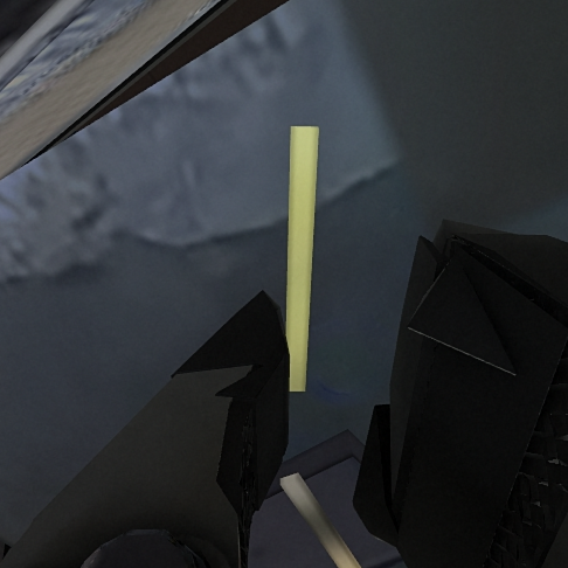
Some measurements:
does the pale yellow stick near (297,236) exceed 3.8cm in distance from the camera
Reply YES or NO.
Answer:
YES
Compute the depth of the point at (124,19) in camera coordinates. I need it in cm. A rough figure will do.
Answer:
10cm
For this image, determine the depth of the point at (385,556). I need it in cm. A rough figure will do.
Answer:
13cm
